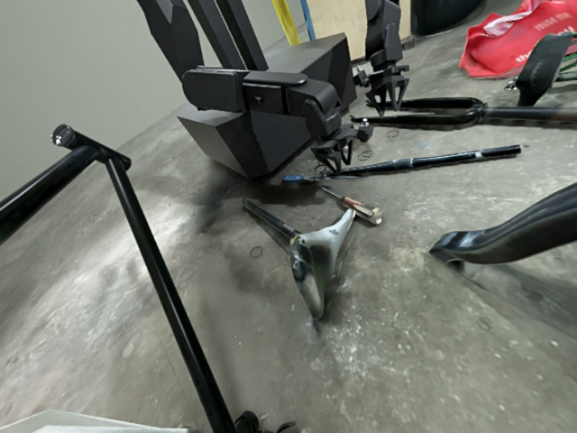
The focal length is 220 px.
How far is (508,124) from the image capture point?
1.865ft

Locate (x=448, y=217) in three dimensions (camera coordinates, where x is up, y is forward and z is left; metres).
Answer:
(-0.003, 0.469, -0.341)

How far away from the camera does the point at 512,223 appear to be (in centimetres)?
28.1

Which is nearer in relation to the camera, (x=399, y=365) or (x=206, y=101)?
(x=399, y=365)

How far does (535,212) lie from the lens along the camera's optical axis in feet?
0.806

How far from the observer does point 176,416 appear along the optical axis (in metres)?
0.422

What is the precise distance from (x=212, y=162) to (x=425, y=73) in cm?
103.5

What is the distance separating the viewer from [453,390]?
30.6 cm

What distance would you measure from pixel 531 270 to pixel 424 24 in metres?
1.313

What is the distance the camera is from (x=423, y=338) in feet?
1.165

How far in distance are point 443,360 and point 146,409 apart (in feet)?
1.858

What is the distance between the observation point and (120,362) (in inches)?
21.81

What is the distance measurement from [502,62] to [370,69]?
1.902 ft

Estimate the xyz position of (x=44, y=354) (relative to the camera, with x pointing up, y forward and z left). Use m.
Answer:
(-0.428, 0.681, 0.754)

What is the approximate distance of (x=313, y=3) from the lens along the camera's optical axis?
1098 millimetres

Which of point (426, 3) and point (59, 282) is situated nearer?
point (59, 282)

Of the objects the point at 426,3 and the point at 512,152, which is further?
the point at 426,3
